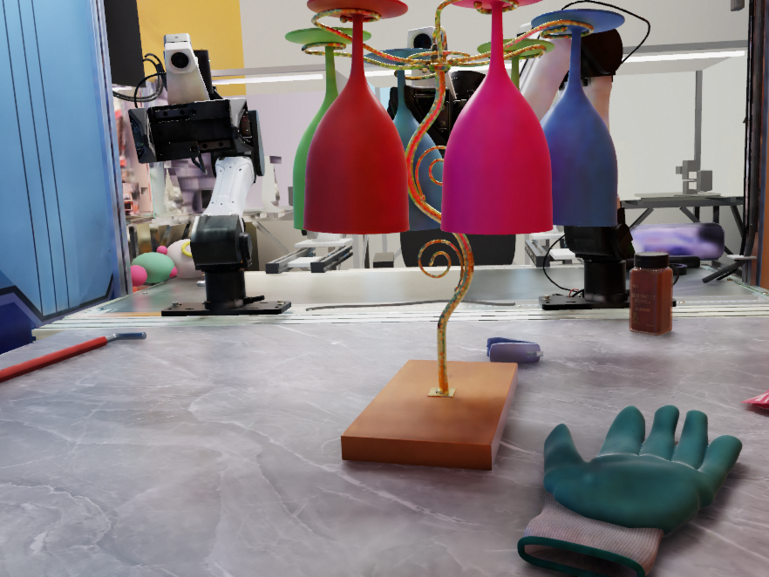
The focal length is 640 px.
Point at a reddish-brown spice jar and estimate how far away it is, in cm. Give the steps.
Location: (647, 315)
Endpoints: (651, 268), (651, 335)
Size in the image = 335 - 268 = 67 px
Real size ≈ 8.9 cm
Distance = focal length * real size / size in the image = 640 * 8.9 / 67 = 85.0 cm
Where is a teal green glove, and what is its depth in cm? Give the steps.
Location: (608, 531)
Endpoints: (544, 468), (699, 510)
Size in the image = sqrt((699 - 544)^2 + (510 - 468)^2) = 161 px
Real size ≈ 9.8 cm
Distance = focal length * real size / size in the image = 640 * 9.8 / 161 = 39.0 cm
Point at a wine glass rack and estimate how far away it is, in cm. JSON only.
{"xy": [439, 410], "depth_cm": 55.1}
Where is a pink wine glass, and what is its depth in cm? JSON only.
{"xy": [501, 162], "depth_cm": 43.1}
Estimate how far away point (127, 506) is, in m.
0.449
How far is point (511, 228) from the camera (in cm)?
43.6
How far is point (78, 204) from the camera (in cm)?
118.1
